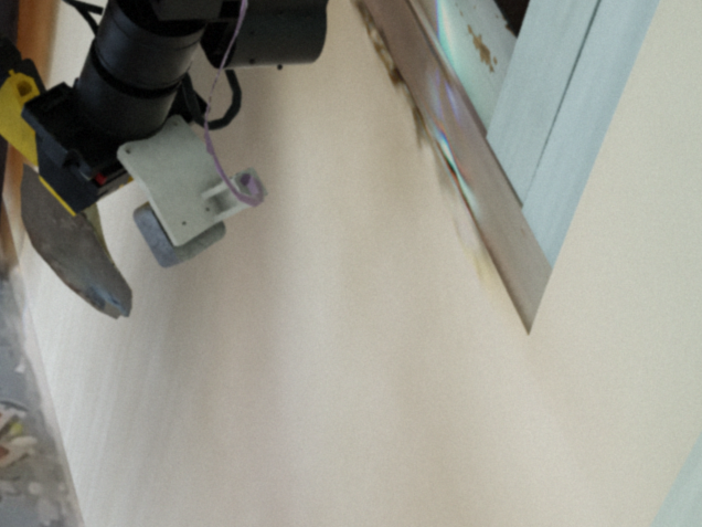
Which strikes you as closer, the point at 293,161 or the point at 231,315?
the point at 293,161

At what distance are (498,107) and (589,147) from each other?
108 millimetres

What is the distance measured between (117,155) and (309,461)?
39.6cm

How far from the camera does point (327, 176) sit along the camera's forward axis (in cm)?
130.0

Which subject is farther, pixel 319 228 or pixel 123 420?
pixel 123 420

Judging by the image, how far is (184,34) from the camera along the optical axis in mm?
1022

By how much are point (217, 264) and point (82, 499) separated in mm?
601

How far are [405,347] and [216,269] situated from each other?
42.7 centimetres

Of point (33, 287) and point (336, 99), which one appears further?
point (33, 287)

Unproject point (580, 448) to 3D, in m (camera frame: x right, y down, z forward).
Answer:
(0.123, 0.099, 0.979)

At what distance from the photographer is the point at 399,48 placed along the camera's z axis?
1.176m

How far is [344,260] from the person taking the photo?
128.4cm

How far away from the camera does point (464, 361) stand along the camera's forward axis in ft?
3.647

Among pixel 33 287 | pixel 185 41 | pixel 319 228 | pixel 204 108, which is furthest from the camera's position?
pixel 33 287

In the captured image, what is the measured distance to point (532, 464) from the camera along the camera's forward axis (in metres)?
1.038

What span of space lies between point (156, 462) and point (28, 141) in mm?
605

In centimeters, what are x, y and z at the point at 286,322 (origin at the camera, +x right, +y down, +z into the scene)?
(-5.0, 4.6, 142.7)

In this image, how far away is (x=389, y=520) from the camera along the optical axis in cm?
125.7

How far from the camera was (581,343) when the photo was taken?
96.3 cm

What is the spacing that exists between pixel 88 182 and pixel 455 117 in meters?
0.224

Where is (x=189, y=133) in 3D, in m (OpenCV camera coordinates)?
(-0.099, -0.079, 1.112)

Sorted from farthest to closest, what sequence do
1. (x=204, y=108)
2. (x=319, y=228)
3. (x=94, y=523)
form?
(x=94, y=523)
(x=319, y=228)
(x=204, y=108)

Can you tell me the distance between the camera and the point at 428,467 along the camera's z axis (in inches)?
46.53
